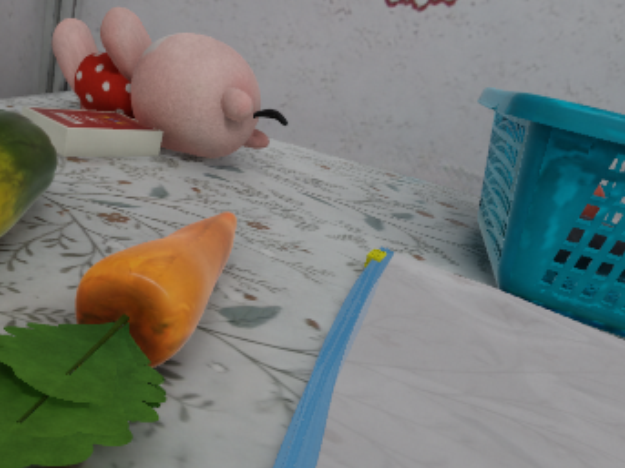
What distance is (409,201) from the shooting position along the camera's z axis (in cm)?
52.9

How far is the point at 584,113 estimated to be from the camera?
0.913ft

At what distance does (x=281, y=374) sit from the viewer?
19.0cm

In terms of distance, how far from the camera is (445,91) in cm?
68.6

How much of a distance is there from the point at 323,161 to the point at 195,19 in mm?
244

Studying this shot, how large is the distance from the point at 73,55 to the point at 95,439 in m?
0.433

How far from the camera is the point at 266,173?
47.8 cm

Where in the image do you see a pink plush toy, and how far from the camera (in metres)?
[204,90], 0.406 metres

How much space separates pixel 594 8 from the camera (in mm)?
661

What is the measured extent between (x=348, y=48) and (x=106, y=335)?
595mm

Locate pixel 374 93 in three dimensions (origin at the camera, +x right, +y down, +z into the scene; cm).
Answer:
(6.3, -16.2, 68.7)

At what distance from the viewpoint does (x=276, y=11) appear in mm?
665

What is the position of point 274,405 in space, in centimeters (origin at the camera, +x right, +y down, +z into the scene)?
(-1.4, 5.6, 17.1)

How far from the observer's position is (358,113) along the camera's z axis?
0.693m
